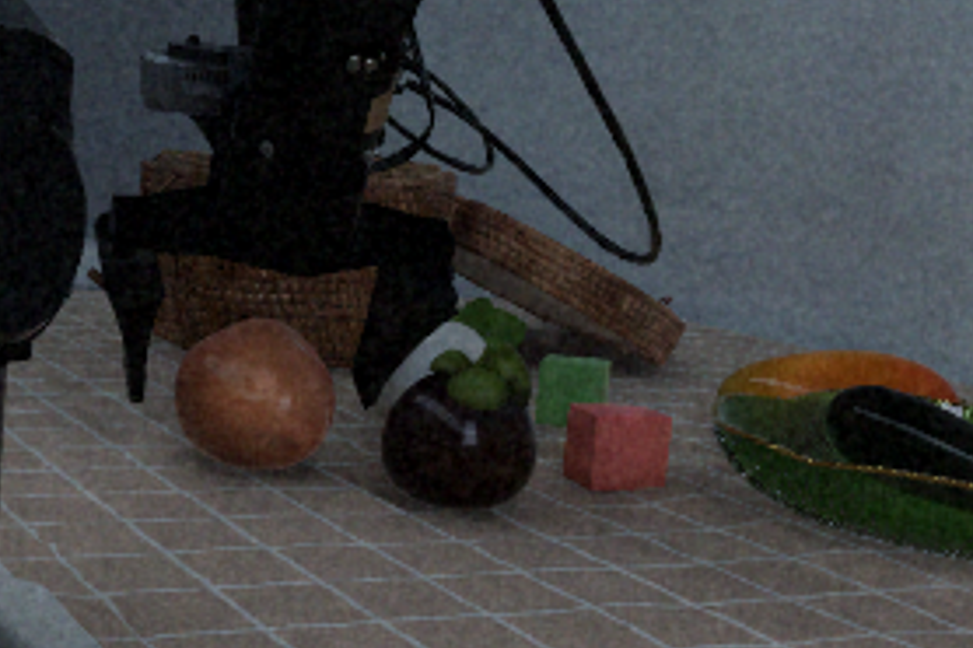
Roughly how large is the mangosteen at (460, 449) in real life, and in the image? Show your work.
True span ≈ 6.4 cm
Opposite edges: (460, 350), (460, 510)
Apparent span = 510 − 350 = 160 px
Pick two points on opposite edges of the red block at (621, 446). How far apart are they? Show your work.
True span ≈ 4.7 cm
Opposite edges: (563, 446), (667, 446)
Apparent span = 667 − 563 = 104 px
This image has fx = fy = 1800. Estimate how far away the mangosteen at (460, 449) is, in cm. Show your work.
Distance = focal length × true span / apparent span = 1800 × 6.4 / 160 = 72.0 cm
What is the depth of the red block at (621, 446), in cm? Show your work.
Distance = focal length × true span / apparent span = 1800 × 4.7 / 104 = 81.3 cm
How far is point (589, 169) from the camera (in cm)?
173.5
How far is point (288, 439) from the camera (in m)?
0.76
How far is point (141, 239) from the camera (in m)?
0.72
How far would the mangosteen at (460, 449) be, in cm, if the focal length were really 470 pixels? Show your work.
Distance = focal length × true span / apparent span = 470 × 6.4 / 160 = 18.8 cm
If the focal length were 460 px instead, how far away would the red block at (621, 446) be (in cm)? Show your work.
Distance = focal length × true span / apparent span = 460 × 4.7 / 104 = 20.8 cm
